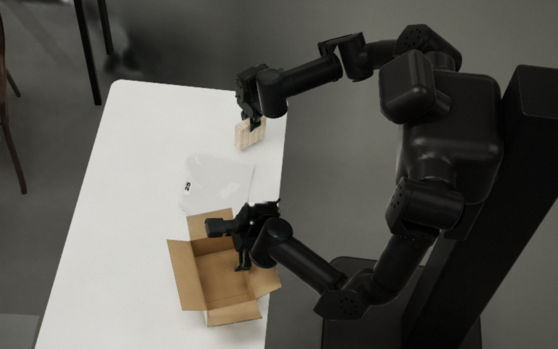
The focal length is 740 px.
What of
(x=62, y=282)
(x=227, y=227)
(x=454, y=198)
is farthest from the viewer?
(x=62, y=282)

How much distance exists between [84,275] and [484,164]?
3.703 ft

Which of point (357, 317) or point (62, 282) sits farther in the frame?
point (62, 282)

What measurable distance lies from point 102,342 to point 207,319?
284mm

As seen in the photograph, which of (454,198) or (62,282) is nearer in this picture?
(454,198)

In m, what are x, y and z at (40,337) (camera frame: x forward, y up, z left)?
(1.939, -0.429, 0.627)

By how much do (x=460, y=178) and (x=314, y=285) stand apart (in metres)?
0.429

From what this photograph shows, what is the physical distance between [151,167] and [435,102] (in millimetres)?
1031

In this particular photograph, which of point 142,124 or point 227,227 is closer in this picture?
point 227,227

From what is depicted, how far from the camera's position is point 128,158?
229.8cm

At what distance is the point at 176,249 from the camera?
1.977 metres

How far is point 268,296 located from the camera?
2053 millimetres

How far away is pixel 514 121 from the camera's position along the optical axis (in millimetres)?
1575

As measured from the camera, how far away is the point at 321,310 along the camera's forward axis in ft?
5.695

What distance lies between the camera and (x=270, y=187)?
7.444ft

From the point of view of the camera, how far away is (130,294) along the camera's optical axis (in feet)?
6.657

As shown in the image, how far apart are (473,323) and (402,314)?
368mm

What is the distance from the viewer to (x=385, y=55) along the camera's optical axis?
1.940 meters

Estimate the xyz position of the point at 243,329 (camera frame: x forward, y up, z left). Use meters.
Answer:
(1.991, -0.416, 0.097)

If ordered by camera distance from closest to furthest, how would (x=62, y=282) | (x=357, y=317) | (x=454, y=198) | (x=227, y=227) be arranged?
(x=454, y=198) → (x=357, y=317) → (x=227, y=227) → (x=62, y=282)

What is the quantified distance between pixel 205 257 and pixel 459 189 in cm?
78.3

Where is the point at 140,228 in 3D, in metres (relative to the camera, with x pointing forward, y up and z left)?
(2.153, -0.158, 0.404)

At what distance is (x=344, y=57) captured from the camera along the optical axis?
80.59 inches
